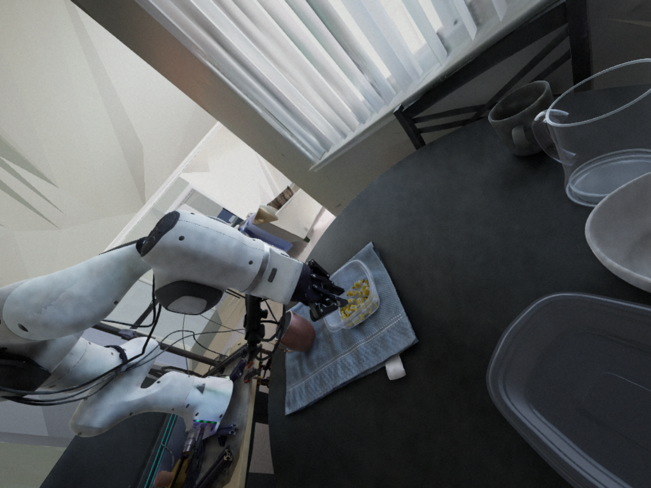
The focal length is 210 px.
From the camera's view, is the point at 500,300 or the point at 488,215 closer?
the point at 500,300

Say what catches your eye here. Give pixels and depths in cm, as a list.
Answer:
- chair [512,41]: 52.7 cm
- copper mug [296,328]: 57.2 cm

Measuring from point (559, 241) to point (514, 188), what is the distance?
149 millimetres

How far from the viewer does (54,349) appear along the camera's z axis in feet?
1.327

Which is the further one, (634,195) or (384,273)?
(384,273)

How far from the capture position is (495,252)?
382 mm

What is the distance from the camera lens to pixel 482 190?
0.475 meters

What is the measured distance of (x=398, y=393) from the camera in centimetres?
37.4

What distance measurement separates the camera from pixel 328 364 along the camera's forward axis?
0.524m

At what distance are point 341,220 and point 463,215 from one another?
20.57 inches

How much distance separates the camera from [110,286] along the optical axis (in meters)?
0.371

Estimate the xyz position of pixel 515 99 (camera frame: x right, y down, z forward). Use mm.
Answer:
(383, -292, 420)

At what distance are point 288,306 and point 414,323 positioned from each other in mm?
556

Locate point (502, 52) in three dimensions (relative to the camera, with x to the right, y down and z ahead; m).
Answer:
(0.472, -0.511, 0.555)

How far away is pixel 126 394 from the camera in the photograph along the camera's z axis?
0.608m

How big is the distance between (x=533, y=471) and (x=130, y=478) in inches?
47.02

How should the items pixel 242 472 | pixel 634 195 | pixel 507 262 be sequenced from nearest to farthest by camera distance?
pixel 634 195 < pixel 507 262 < pixel 242 472

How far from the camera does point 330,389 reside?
476 mm
